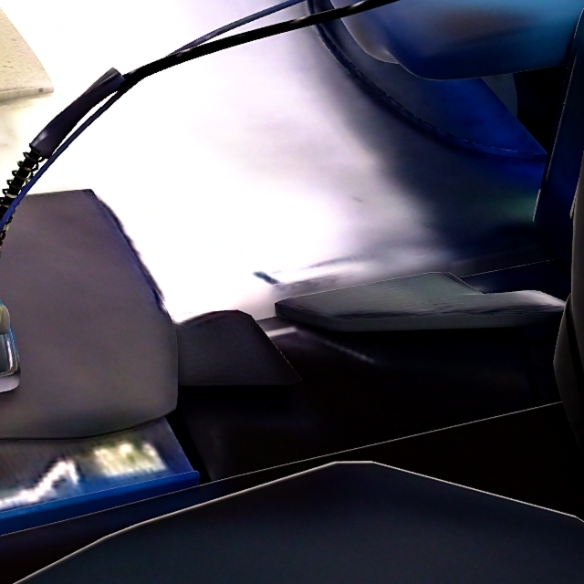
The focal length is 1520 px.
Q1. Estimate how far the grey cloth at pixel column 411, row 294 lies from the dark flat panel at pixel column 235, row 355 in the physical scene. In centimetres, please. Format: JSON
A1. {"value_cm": 14.9}

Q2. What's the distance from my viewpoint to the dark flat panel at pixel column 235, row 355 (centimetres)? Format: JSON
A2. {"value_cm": 108.6}

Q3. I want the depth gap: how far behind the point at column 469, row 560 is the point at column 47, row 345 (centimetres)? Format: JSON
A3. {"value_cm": 21.9}

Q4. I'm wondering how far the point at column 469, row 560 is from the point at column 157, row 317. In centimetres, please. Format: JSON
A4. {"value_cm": 34.6}

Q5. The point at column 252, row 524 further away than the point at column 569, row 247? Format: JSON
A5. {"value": false}

